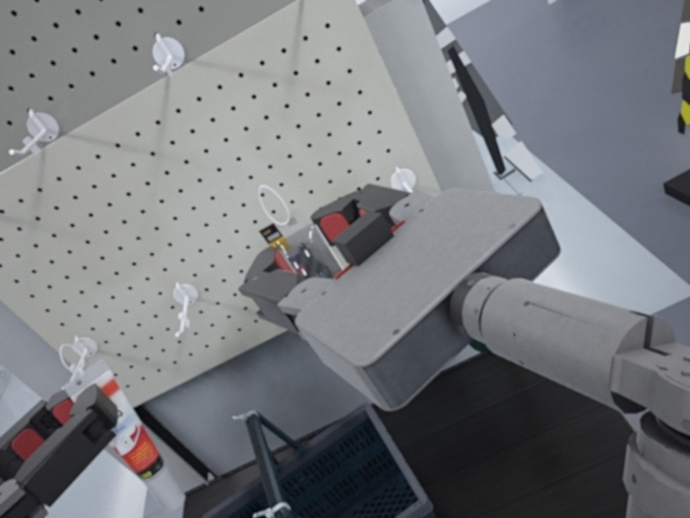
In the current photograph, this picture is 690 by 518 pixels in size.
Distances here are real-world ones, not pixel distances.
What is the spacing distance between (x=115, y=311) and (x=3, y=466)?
0.24 metres

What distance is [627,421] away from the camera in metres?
0.79

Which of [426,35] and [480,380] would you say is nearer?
[426,35]

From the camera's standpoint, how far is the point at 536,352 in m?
0.29

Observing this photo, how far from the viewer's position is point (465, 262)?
1.219ft

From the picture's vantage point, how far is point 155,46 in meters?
0.63

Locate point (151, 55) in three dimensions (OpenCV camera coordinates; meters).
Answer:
(-0.219, -0.230, 0.636)

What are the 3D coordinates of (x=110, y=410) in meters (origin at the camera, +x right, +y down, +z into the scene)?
(-0.262, 0.169, 0.627)

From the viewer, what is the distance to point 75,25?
0.61 metres

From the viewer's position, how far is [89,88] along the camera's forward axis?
0.64 m

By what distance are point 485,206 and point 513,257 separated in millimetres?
56

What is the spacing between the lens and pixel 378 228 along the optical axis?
449mm

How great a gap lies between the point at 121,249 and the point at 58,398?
0.21 meters

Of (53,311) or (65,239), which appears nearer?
(65,239)

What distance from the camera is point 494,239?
376 millimetres

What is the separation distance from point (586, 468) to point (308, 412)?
0.47m

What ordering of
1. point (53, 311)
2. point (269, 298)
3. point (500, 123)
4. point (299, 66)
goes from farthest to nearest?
point (500, 123) > point (53, 311) > point (299, 66) > point (269, 298)
